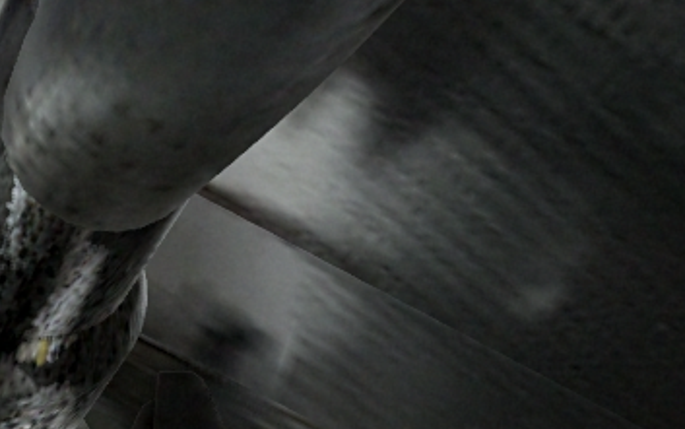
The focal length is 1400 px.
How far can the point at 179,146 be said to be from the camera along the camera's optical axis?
96 mm

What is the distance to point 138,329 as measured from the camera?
138mm

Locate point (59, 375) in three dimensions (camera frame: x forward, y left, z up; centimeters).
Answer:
(13.0, 2.6, -1.5)

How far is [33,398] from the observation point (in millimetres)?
130

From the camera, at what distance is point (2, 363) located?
12.7 centimetres

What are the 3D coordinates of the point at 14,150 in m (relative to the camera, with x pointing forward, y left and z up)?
(0.107, 0.026, 0.005)

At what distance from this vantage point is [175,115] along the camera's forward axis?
0.091 m

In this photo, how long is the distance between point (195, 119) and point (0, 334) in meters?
0.044

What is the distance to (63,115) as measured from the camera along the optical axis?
0.098 m

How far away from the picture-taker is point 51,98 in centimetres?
9.8

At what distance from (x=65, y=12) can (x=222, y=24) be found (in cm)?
1.6

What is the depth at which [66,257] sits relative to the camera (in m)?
0.116

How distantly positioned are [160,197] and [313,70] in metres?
0.023

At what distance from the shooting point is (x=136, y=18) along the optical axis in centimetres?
8.5

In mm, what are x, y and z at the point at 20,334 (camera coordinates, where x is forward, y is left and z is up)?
(126, 29, -11)
